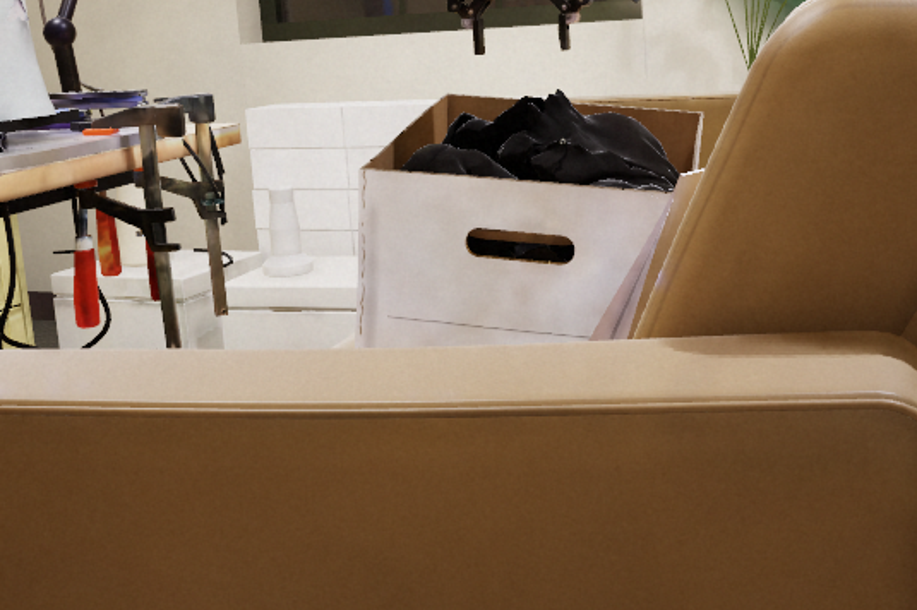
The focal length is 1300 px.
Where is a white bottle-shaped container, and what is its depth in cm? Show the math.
Pixel: (287, 242)
Edge pixels: (287, 185), (287, 277)
Size in pixels = 277 - 185 = 92 px
Real size ≈ 21.5 cm
Distance = focal length · real size / size in pixels = 1300 · 21.5 / 92 = 303.8 cm
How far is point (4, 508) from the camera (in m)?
0.579
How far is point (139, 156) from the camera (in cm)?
138.6
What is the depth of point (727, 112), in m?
2.340
